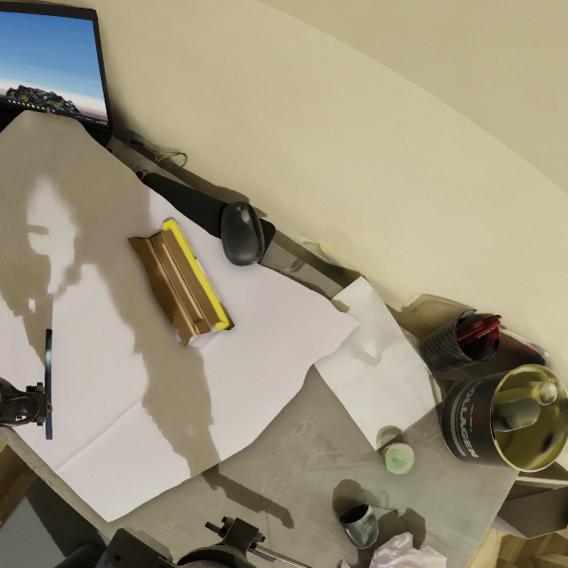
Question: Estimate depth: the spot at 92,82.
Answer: 57.5 cm

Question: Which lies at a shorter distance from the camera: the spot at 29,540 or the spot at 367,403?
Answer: the spot at 367,403

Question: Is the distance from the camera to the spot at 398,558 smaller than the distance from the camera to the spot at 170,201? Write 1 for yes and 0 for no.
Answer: 1

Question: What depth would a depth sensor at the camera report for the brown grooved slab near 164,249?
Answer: 60.6 cm

